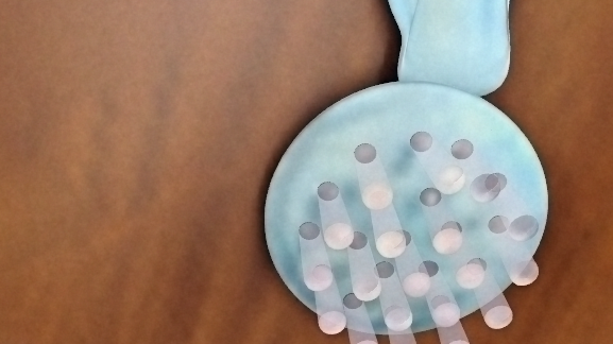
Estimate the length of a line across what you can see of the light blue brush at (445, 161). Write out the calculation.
Real size ≈ 3.7 cm
Endpoints: (279, 161), (539, 161)
Size in pixels = 539 - 279 = 260 px
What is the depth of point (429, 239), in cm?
12.3
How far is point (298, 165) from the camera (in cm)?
11.6
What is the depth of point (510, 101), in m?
0.127
